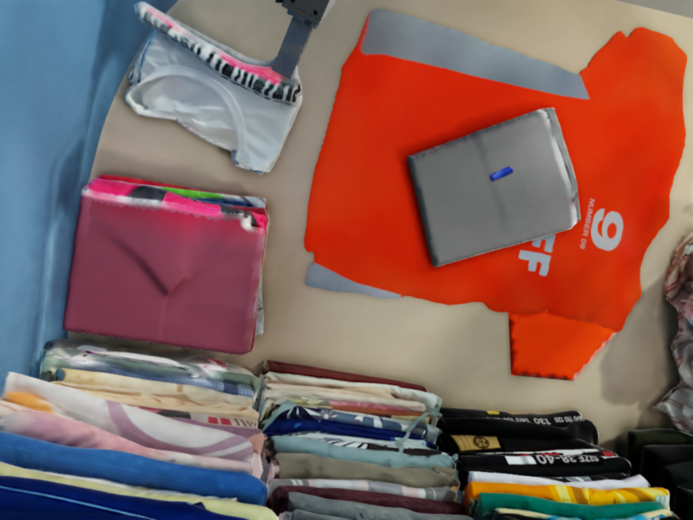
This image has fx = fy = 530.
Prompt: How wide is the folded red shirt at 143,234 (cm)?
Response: 25.8

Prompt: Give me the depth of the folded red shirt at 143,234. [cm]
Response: 72.6

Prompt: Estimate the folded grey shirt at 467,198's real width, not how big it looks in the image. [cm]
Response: 25.5

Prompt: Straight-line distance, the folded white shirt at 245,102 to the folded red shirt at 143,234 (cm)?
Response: 23.7

